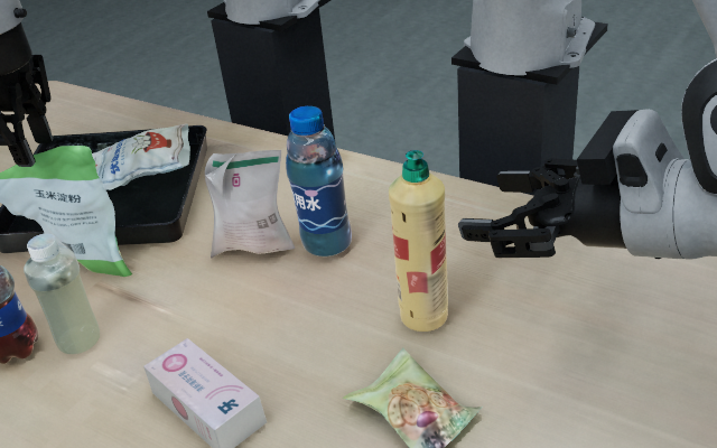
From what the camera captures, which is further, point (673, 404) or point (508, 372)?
point (508, 372)

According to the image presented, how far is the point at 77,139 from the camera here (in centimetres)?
138.8

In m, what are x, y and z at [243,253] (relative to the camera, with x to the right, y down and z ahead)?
(-0.158, 0.041, 1.145)

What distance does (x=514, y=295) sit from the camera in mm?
1028

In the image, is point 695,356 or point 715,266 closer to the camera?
point 695,356

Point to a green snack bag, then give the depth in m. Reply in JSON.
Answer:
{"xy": [428, 410], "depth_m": 0.861}

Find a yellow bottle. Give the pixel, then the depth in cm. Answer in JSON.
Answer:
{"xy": [419, 277], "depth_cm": 93.5}

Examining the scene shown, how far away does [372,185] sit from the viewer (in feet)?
4.11

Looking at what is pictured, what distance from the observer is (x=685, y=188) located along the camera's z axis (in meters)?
0.70

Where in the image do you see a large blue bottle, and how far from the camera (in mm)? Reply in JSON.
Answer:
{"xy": [326, 227], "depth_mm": 1086}

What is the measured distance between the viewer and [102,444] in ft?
2.94

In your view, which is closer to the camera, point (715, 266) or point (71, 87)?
point (715, 266)

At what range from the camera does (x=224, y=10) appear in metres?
1.51

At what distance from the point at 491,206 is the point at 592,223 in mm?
428

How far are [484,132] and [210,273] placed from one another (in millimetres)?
483

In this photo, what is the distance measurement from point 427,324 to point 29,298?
1.750 feet

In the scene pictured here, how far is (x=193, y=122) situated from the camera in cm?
146.4

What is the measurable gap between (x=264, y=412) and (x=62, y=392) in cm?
24.6

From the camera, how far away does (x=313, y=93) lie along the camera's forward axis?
159.0 cm

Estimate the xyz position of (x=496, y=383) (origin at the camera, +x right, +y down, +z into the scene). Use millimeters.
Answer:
(152, 175, 915)
